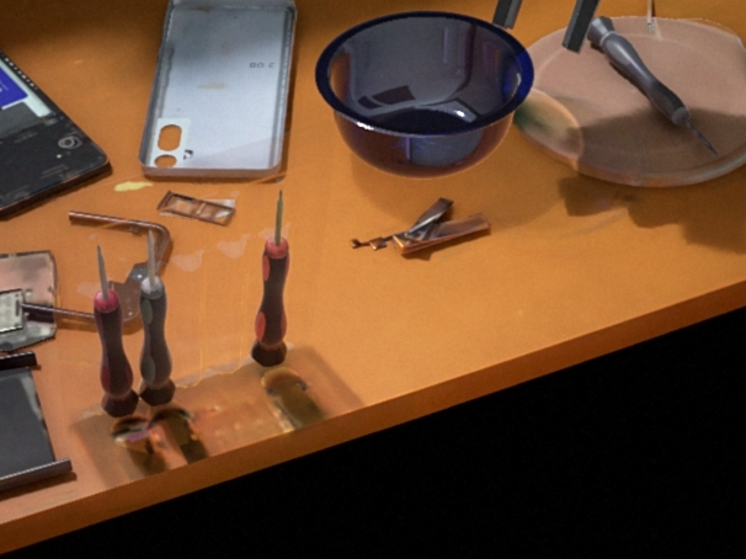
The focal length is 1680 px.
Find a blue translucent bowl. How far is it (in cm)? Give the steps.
Location: (377, 86)
Opposite edges: (321, 95), (527, 95)
Size in the image = 527 − 321 = 206 px
Physical size ≈ 11.2 cm
Distance = focal length × physical size ÷ size in the image = 1680 × 11.2 ÷ 206 = 91.3 cm
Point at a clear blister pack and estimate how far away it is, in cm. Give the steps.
Location: (208, 270)
Opposite edges: (54, 317), (323, 240)
Size in the image = √((323 − 54)² + (317 − 240)²) = 280 px
Physical size ≈ 12.6 cm
Distance = focal length × physical size ÷ size in the image = 1680 × 12.6 ÷ 280 = 75.6 cm
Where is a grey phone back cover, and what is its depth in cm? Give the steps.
Location: (236, 73)
Opposite edges: (153, 78), (288, 92)
Size in the image = √((288 − 153)² + (92 − 78)²) = 136 px
Physical size ≈ 8.1 cm
Distance = focal length × physical size ÷ size in the image = 1680 × 8.1 ÷ 136 = 100.1 cm
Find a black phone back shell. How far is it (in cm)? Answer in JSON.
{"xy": [0, 419], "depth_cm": 80.8}
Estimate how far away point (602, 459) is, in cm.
94.4
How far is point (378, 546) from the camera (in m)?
0.908
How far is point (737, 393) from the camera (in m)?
0.957
